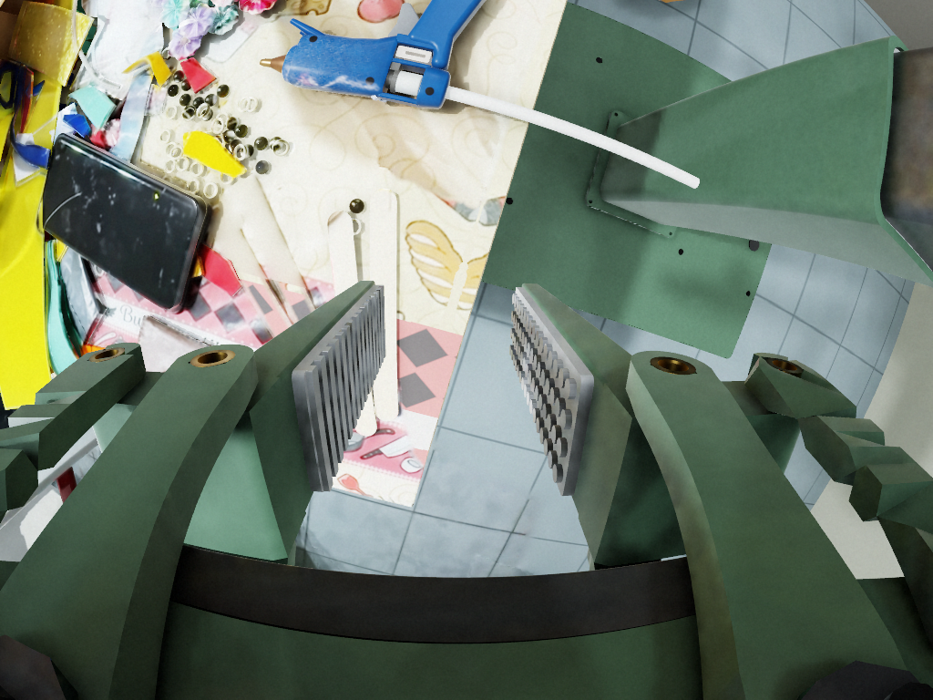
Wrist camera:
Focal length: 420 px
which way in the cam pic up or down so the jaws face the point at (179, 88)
Up
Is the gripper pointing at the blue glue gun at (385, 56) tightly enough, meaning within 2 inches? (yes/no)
No
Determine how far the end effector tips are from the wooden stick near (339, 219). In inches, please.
4.9 inches
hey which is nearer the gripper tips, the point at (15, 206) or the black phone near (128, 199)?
The black phone near (128, 199)
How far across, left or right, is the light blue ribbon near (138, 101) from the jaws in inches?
Left: 7.8 inches
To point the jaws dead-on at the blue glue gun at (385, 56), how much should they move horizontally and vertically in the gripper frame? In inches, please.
Left: 1.3 inches / up: 4.5 inches
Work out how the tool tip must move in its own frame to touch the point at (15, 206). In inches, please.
Left: 12.6 inches / up: 3.0 inches / forward: 3.2 inches
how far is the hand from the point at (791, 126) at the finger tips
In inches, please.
12.6 inches
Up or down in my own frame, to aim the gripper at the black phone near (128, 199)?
Up
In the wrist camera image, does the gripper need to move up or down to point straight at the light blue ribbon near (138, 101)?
Up
